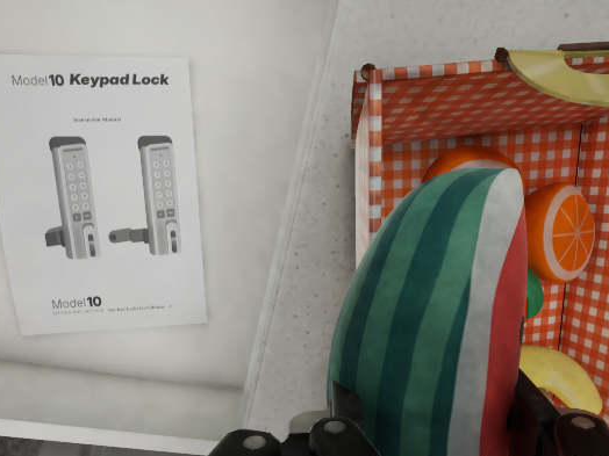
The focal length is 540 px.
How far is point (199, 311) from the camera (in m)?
0.470
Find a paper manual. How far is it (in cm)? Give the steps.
Location: (67, 248)
Endpoints: (80, 55), (99, 329)
Size in pixels = √((99 - 80)² + (329 - 55)²) = 275 px
Actual size ≈ 21.5 cm
Depth = focal length × actual size / size in pixels = 540 × 21.5 / 275 = 42.2 cm
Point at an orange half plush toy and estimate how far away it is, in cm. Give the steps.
Location: (566, 214)
Endpoints: (557, 182), (563, 282)
Size in pixels = √((563 - 557)² + (282 - 182)²) = 100 px
Actual size ≈ 5.5 cm
Depth = focal length × actual size / size in pixels = 540 × 5.5 / 100 = 29.7 cm
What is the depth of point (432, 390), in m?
0.134
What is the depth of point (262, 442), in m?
0.118
